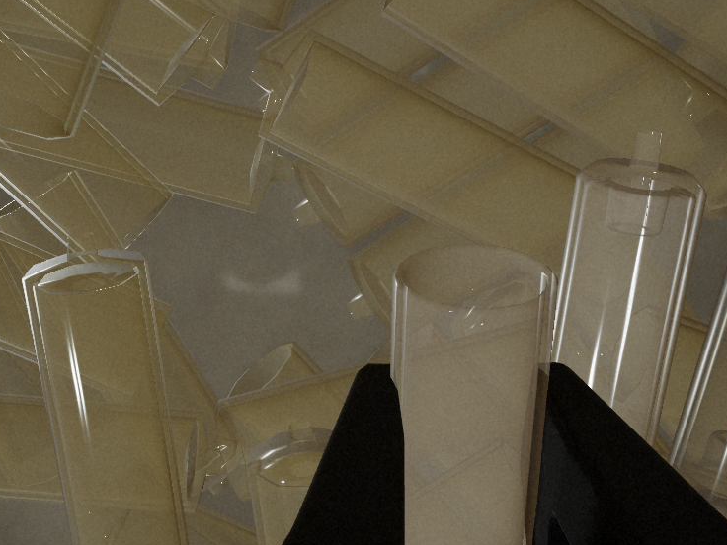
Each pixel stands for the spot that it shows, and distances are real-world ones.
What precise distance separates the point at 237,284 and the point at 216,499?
0.04 m

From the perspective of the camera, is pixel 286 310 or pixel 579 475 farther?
pixel 286 310

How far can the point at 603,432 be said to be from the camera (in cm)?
8.8

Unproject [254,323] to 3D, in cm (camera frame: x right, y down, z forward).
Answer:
(-1.7, 0.8, 16.7)

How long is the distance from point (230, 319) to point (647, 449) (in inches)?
3.63

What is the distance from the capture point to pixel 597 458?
0.274ft

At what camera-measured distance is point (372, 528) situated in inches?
2.87

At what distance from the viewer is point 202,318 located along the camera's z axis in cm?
16.7

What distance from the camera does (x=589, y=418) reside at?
9.1 centimetres

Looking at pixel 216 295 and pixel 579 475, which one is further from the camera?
pixel 216 295

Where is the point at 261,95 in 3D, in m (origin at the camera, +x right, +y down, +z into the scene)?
(-0.015, -0.025, 0.156)

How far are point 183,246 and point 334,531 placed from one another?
0.315 feet

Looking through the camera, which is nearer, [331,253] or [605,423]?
[605,423]

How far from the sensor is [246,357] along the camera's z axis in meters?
0.17

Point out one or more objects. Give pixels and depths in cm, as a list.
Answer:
- translucent vial [121,534]: 13.0 cm

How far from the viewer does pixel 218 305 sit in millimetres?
166

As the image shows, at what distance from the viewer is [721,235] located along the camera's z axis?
0.537 ft
